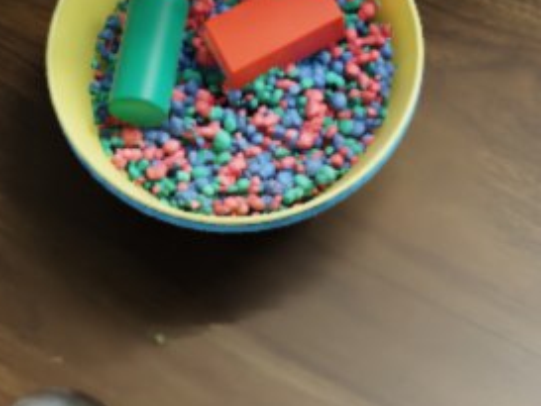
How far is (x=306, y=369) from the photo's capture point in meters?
2.039

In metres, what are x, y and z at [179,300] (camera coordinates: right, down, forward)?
(-0.043, 0.046, 2.057)

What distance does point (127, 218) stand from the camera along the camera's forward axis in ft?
6.809

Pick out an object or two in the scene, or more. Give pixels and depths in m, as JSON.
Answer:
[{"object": "red block", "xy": [254, 36], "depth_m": 2.021}, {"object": "yellow bowl", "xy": [68, 62], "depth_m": 2.044}]

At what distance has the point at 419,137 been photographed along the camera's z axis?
2088 mm

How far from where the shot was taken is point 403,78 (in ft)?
6.676

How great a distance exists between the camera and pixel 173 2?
2042mm

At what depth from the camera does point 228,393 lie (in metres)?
2.036

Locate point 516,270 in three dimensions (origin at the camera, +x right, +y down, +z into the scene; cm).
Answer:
(11.6, 3.2, 205.7)

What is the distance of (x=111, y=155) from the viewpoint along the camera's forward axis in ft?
6.723

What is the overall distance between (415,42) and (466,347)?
0.476ft

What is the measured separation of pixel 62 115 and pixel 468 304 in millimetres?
212

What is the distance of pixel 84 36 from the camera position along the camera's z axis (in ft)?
6.754
